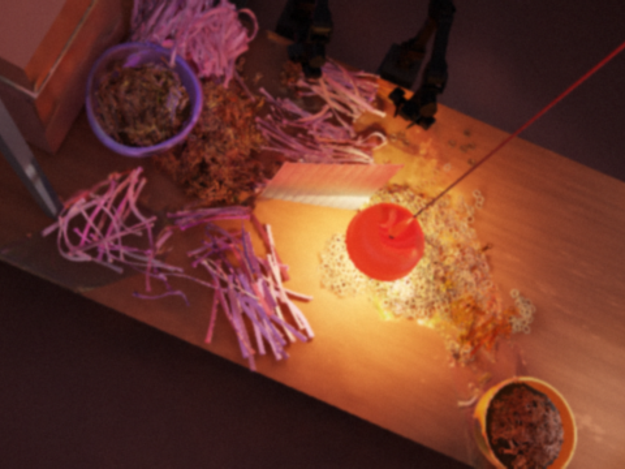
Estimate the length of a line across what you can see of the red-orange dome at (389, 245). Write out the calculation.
Physical size ≈ 25.7 cm
Endpoints: (357, 213), (413, 269)
Size in the image = √((413 - 357)² + (269 - 213)²) = 79 px
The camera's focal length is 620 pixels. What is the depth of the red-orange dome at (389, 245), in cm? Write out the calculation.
Distance = focal length × physical size / size in the image = 620 × 25.7 / 79 = 201.7 cm
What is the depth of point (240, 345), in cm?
209.1
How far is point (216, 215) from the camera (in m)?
2.185
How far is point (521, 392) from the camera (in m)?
2.063
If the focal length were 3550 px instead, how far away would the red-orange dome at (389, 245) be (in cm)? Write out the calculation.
Distance = focal length × physical size / size in the image = 3550 × 25.7 / 79 = 1154.9 cm
